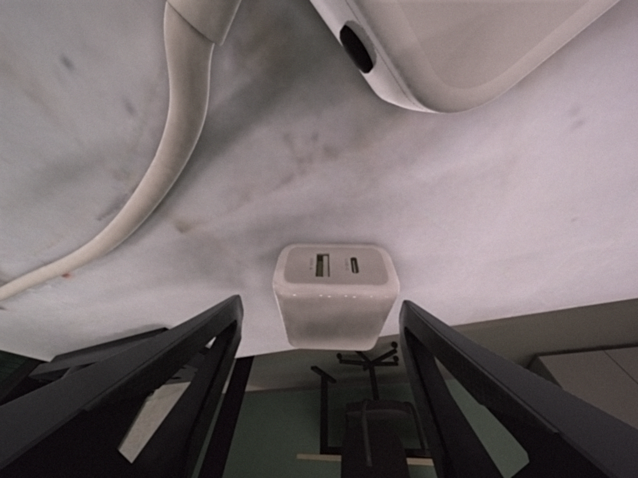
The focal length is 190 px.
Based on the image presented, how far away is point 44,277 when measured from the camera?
0.096 metres

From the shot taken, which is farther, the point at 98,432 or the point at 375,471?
the point at 375,471

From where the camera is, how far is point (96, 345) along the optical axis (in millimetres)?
176

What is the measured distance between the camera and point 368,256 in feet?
0.250

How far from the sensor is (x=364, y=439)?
1.263 meters

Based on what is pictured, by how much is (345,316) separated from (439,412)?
4.6cm

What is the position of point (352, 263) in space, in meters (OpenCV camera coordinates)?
(0.014, 0.010, 0.076)

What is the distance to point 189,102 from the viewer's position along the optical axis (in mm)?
42

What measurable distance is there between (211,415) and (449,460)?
3.29 inches

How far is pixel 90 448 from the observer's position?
1.44 inches

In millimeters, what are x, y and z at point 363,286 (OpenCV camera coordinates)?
(16, 17, 65)

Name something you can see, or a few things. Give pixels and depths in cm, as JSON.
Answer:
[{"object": "white wall charger plug", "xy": [329, 282], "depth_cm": 6.6}]

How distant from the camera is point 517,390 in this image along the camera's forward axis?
41mm

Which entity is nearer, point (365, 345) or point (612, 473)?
point (612, 473)

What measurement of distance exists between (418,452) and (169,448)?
6.134 feet

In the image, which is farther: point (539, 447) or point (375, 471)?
point (375, 471)

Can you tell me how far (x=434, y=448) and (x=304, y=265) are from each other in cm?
7.6

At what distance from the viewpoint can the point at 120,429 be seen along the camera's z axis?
0.495 feet
